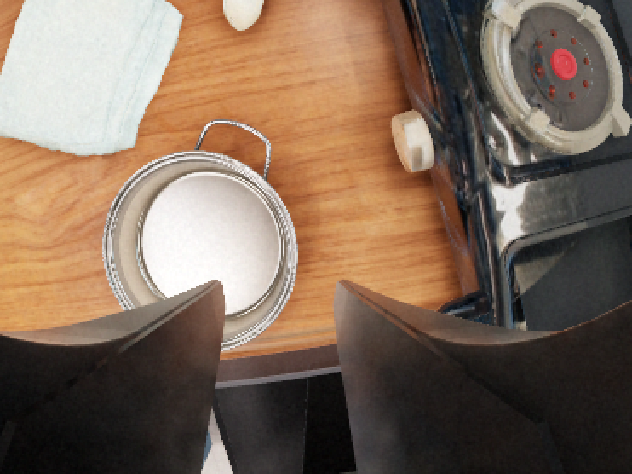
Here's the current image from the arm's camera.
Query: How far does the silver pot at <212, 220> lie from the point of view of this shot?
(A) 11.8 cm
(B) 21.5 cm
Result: B
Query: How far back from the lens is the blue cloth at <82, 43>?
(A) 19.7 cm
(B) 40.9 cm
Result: A
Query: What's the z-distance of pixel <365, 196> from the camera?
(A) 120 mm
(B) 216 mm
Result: B
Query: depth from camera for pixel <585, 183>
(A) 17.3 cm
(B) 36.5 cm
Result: A
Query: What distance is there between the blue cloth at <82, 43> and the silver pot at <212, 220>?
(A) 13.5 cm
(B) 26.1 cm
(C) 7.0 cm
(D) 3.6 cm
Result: A
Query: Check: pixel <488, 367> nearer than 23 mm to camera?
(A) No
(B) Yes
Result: A
